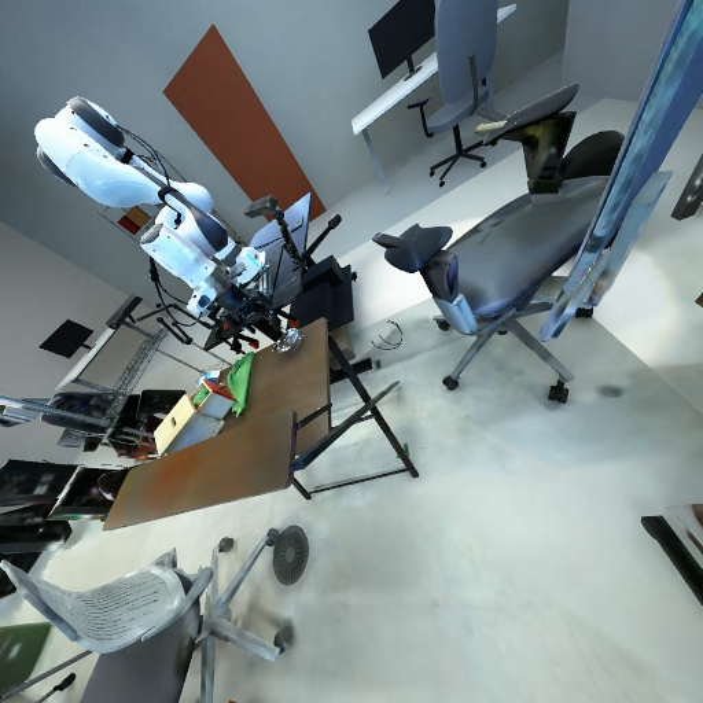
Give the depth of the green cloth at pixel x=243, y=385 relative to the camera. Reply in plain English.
The depth of the green cloth at pixel x=243, y=385 is 0.810 m.
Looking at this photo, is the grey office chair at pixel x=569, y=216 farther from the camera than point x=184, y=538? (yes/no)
no
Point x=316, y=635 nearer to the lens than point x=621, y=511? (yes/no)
no
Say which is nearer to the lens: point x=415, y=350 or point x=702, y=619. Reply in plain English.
Of point x=415, y=350 and point x=702, y=619, the shallower in depth is point x=702, y=619.
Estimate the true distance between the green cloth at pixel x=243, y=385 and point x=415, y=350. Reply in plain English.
In the real scene, the green cloth at pixel x=243, y=385 and point x=415, y=350 are separated by 0.986 m, point to point.
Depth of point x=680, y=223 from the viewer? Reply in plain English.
Along the camera's viewing axis, point x=680, y=223 is 1.046 m out.
